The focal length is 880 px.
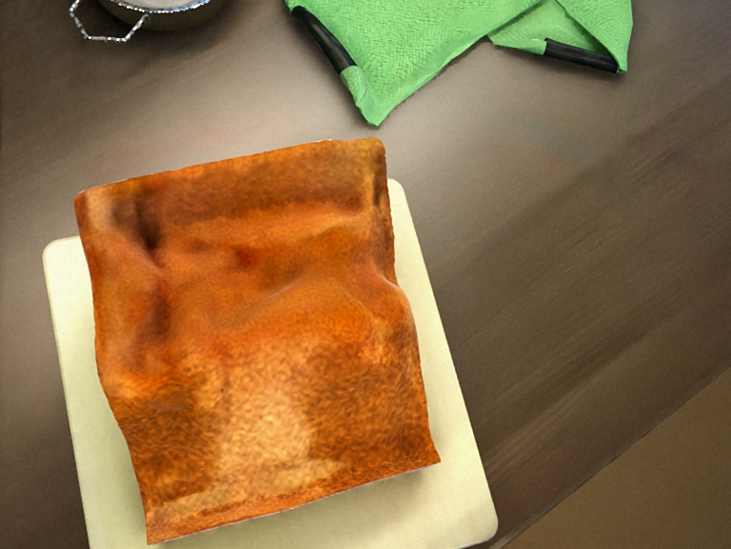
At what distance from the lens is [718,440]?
13.22 inches

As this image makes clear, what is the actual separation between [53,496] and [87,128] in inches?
7.60

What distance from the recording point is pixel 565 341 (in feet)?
1.56

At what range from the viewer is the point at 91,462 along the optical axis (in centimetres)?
31.9

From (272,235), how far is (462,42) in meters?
0.27

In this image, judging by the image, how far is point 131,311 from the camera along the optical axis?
0.26m

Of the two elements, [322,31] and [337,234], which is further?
[322,31]

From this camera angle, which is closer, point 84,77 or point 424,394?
point 424,394

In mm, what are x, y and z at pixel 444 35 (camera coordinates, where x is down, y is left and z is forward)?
(-139, -46, 510)

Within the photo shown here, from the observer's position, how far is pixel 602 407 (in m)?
0.47

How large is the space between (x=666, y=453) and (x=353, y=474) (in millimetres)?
122

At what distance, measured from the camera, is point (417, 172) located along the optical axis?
0.49 meters

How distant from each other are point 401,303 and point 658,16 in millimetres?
353

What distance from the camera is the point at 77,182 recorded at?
18.31 inches

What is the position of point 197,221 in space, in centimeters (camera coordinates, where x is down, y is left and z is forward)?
(-1.8, 5.6, 29.2)

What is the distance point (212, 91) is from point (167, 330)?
256mm

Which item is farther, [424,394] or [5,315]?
[5,315]

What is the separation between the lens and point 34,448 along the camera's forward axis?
423 mm

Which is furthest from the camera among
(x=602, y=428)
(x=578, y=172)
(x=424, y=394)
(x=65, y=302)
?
(x=578, y=172)

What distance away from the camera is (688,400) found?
1.112 feet

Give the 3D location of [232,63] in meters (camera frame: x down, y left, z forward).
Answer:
(-0.120, 0.075, 0.498)

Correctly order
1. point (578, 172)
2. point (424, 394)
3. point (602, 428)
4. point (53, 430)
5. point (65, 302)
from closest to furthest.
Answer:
point (424, 394), point (65, 302), point (53, 430), point (602, 428), point (578, 172)

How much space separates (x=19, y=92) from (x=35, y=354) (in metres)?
0.14
